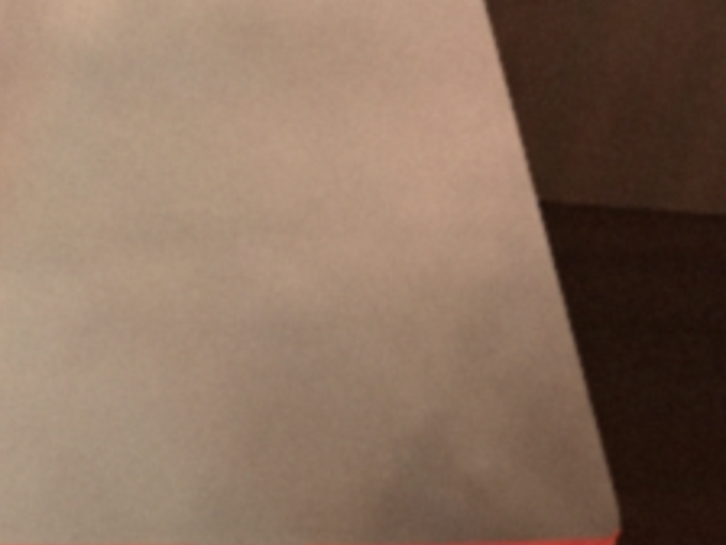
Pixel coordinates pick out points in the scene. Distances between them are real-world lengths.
Question: Tell me how far it is between the spot at x=669, y=89 and the spot at x=241, y=144.
Answer: 304 mm

Question: Tell me how far it is between the spot at x=520, y=89 and the spot at x=241, y=429.
Answer: 303 mm

Question: Tell me how far it is between the spot at x=529, y=89 and the spot at x=714, y=439.
Answer: 112 mm

Question: Looking at this photo, would you say the spot at x=241, y=429 is nearer to the camera than the spot at x=520, y=89? Return a boolean.
Answer: True

